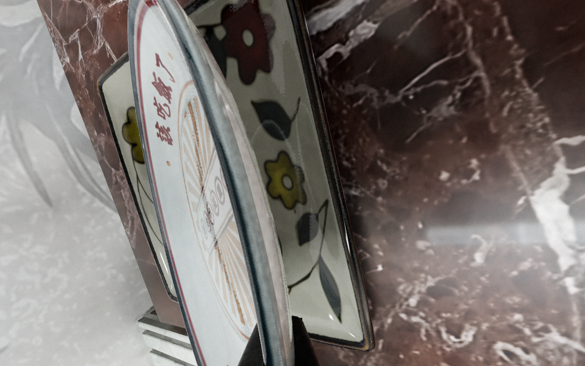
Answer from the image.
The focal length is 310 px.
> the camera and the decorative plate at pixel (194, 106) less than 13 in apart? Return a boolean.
true
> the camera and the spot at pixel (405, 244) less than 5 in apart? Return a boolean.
false
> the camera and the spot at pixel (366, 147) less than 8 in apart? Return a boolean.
true
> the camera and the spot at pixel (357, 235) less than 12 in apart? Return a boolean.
true
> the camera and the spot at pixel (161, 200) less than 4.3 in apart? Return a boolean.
false
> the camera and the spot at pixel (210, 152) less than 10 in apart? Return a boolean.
true
